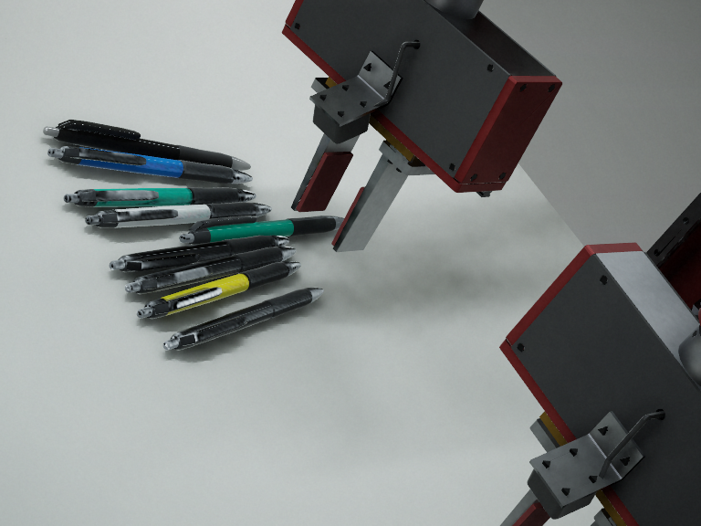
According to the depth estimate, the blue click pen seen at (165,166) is 119 cm from the camera.
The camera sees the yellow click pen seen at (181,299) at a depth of 110 cm.
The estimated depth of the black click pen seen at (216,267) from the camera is 115 cm.
